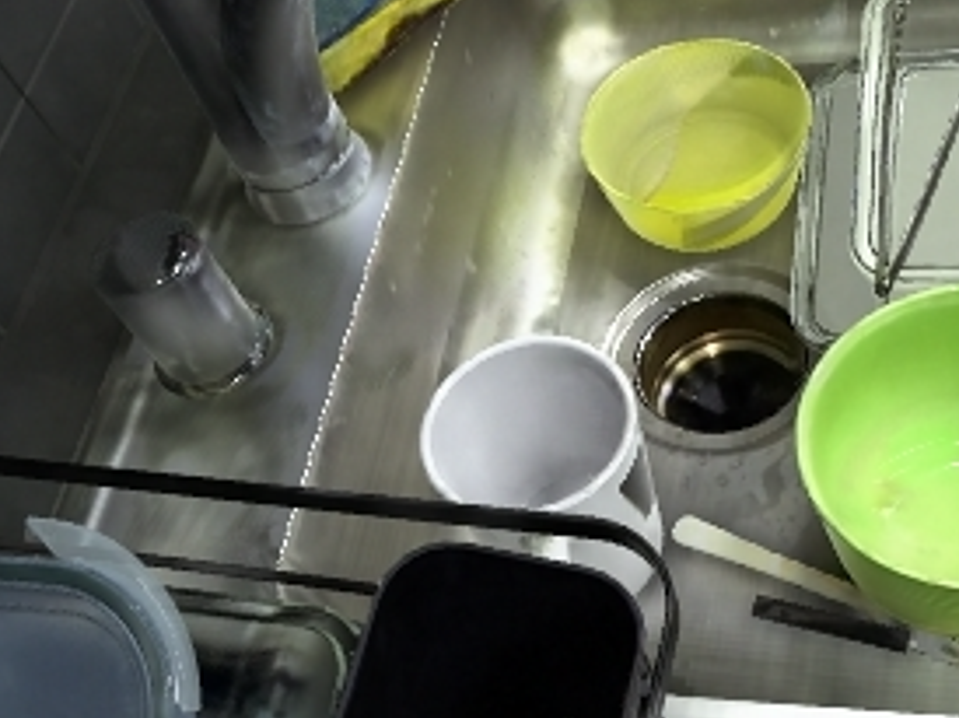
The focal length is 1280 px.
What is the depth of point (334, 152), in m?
0.54
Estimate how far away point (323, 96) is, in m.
0.52
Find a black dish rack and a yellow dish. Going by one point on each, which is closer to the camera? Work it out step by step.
Black dish rack: pixel (113, 474), depth ~ 33.8 cm
Yellow dish: pixel (670, 145), depth ~ 70.9 cm
Compare the depths: 33.8 < 70.9
Closer: black dish rack
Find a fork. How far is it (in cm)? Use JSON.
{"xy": [771, 562], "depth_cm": 57.1}
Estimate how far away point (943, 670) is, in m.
0.54
